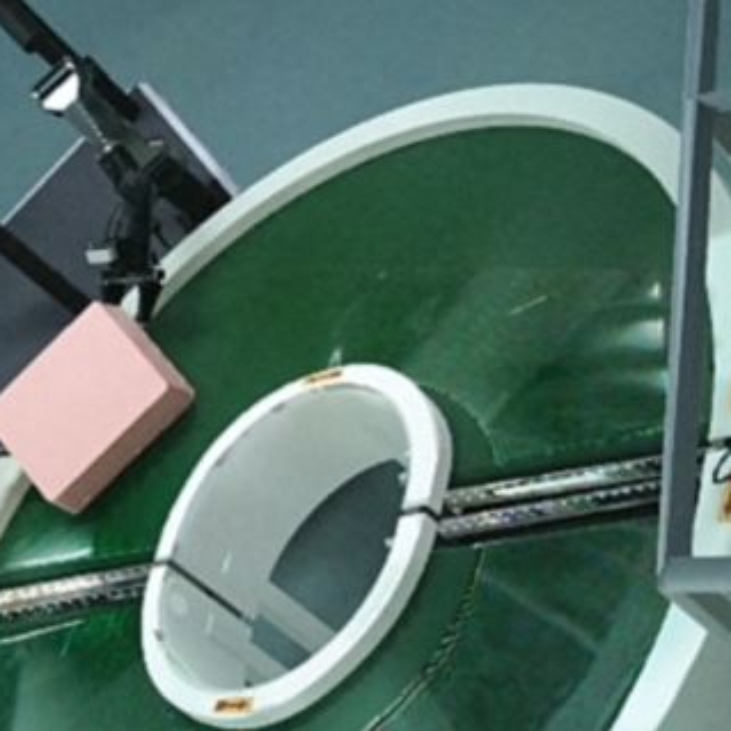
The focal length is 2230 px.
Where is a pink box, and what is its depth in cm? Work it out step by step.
Location: (95, 376)
Opposite edges: (23, 469), (153, 342)
Apparent size = √((153 - 23)² + (469 - 342)²) = 182 px
Actual size ≈ 31.4 cm
Depth = focal length × actual size / apparent size = 2230 × 31.4 / 182 = 384.7 cm
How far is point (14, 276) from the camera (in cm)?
462.0
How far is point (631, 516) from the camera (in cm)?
309.4
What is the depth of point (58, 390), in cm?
385.0
